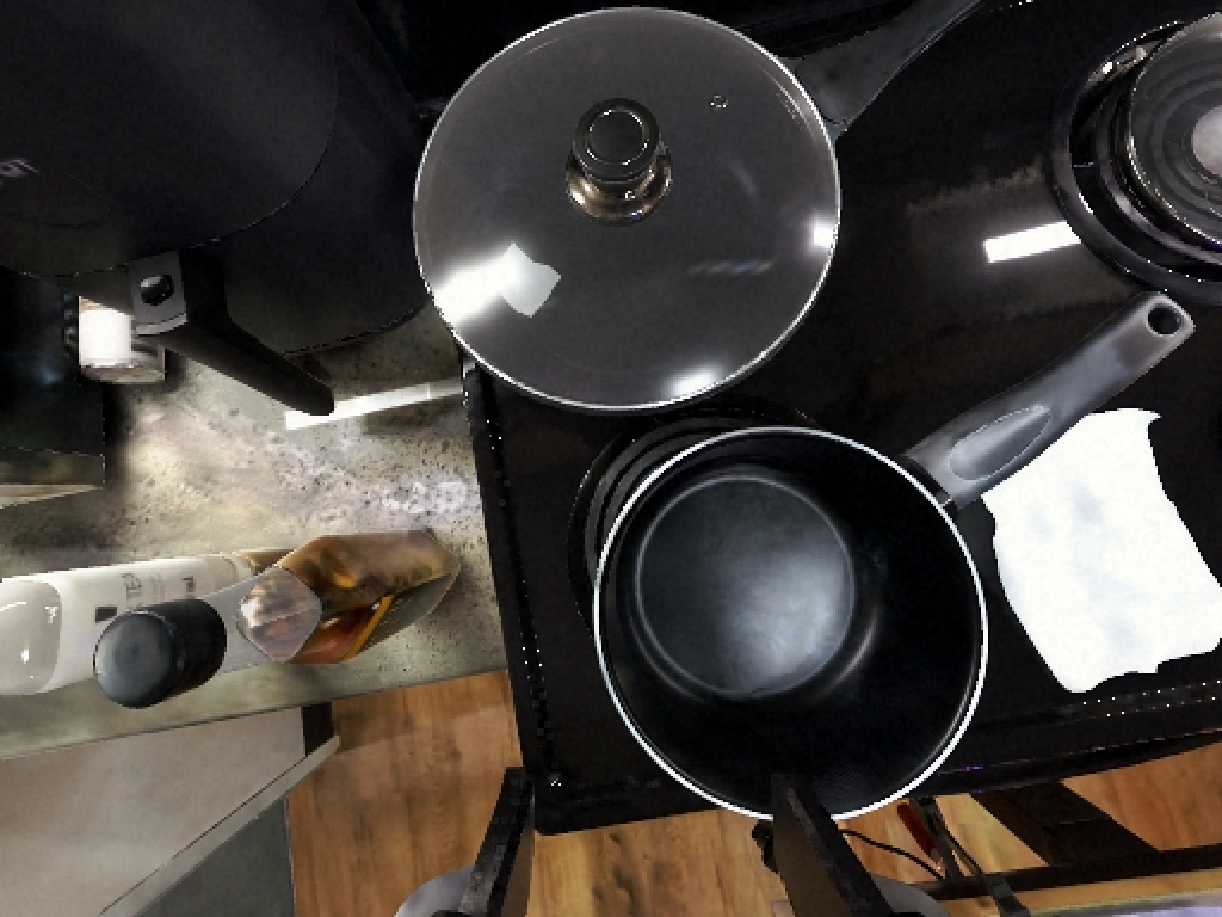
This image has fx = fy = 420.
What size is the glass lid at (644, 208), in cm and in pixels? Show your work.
Physical span ≈ 26.2 cm
Edge pixels: (413, 208), (839, 208)
Span in the image = 839 − 413 = 426 px
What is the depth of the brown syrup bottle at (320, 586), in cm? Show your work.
Physical span ≈ 7.4 cm
Edge pixels: (301, 547), (355, 655)
Span in the image = √((355 − 301)² + (655 − 547)²) = 121 px
Depth = focal length × physical span ÷ span in the image = 420 × 7.4 ÷ 121 = 25.7 cm
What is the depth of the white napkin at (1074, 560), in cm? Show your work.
Physical span ≈ 13.1 cm
Edge pixels: (1002, 587), (1180, 522)
Span in the image = √((1180 − 1002)² + (587 − 522)²) = 189 px
Depth = focal length × physical span ÷ span in the image = 420 × 13.1 ÷ 189 = 29.1 cm
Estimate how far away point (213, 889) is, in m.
1.199
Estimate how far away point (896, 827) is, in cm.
108.9
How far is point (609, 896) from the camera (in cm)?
112.5
